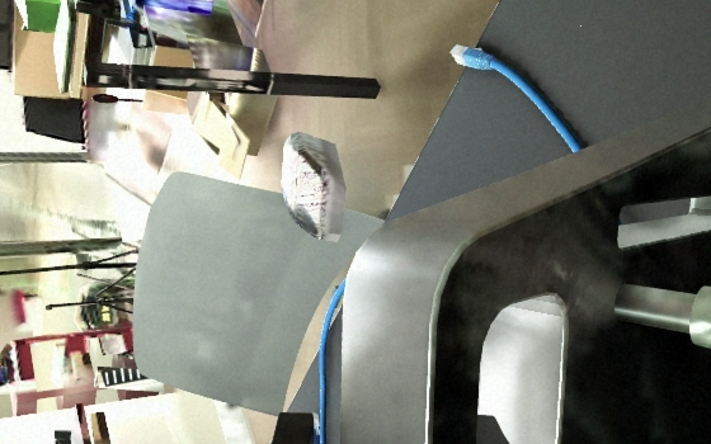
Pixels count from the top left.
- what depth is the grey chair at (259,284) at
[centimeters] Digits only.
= 114.1
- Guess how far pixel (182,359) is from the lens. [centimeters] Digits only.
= 121.7
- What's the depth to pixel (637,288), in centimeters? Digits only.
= 16.0
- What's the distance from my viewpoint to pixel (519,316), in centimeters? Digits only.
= 15.3
